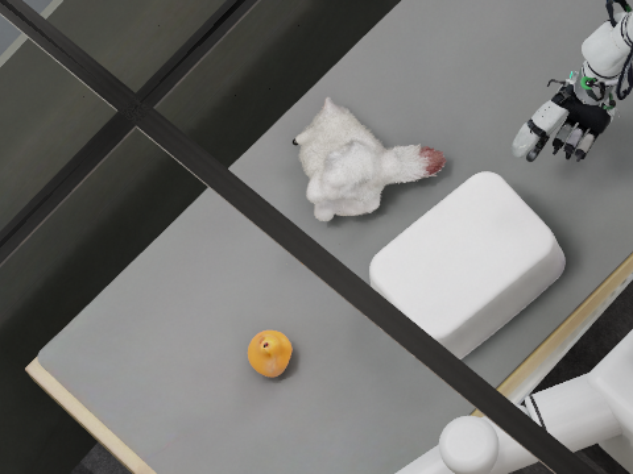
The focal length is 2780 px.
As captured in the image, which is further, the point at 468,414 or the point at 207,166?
the point at 468,414

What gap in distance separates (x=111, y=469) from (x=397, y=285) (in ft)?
3.606

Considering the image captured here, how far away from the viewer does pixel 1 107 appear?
4.220m

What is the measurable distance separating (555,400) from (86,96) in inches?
39.28

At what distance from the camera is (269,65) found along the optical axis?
4.866 meters

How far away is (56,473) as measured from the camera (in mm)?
5210

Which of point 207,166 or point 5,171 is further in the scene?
point 5,171

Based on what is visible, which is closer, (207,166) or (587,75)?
(207,166)

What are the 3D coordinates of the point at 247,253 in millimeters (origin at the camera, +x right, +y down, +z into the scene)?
(-112, 27, 4515)

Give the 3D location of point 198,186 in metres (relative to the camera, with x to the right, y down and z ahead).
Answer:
(-0.210, -0.090, 4.938)

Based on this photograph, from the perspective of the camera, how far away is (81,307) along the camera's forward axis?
486.1 centimetres

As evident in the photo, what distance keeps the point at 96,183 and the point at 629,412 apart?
1173 millimetres

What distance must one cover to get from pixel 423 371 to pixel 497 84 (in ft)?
1.671

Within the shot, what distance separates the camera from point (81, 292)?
4.826 m

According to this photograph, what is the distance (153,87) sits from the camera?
243.1 cm

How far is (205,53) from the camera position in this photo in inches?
95.89

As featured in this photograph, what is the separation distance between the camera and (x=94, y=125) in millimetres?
4490
